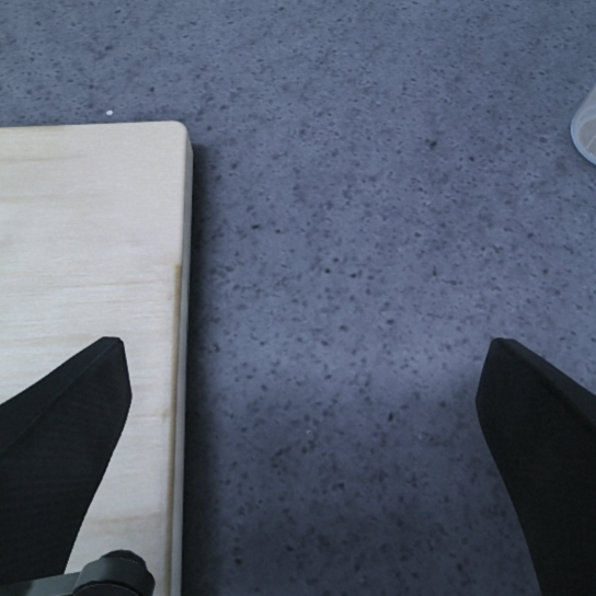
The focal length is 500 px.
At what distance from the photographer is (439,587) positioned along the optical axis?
0.519 feet

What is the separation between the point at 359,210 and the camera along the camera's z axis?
0.224 m

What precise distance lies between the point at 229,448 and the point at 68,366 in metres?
0.085

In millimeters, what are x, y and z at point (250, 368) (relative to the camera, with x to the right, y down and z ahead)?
(-18, 27, 191)

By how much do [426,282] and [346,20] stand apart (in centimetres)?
16.5

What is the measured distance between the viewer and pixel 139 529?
14.8 cm

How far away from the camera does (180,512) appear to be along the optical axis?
0.524 feet

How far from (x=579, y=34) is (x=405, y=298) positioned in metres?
0.198

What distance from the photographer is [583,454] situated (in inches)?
3.28

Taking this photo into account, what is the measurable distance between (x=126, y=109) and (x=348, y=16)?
0.434 ft

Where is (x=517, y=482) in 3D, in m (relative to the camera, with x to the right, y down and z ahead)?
(0.049, 0.041, 0.108)

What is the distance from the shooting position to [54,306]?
180 millimetres

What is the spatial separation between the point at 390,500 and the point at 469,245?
111 mm

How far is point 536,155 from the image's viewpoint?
0.239 meters

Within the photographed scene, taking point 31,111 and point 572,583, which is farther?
point 31,111

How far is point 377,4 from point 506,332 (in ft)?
0.667

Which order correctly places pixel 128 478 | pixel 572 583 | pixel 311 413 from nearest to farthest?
pixel 572 583, pixel 128 478, pixel 311 413

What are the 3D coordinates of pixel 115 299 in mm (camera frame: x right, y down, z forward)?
(-65, 1, 181)

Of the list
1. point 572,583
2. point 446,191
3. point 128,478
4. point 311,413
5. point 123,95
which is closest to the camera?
point 572,583

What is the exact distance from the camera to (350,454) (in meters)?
0.177

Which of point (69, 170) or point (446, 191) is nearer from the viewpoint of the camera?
point (69, 170)

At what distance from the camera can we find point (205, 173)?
23.2 cm

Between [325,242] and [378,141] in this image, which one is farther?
[378,141]
